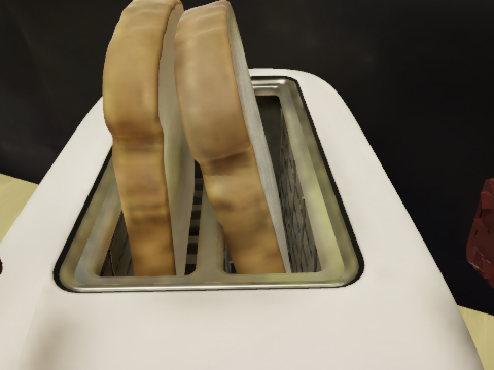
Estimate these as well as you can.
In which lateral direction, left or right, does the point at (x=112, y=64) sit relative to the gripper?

Left.

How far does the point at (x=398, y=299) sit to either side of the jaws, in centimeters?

Right by 4.2 centimeters.

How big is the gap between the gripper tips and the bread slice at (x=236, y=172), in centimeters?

Approximately 4.8 centimeters.

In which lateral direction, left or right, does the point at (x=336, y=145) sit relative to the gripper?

Right.

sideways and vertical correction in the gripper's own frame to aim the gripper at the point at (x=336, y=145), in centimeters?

Right by 4.2 centimeters; down by 1.5 centimeters.

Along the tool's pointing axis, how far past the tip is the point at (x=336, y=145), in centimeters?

Approximately 8.9 centimeters.

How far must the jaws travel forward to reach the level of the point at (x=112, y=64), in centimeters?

Approximately 5.6 centimeters.

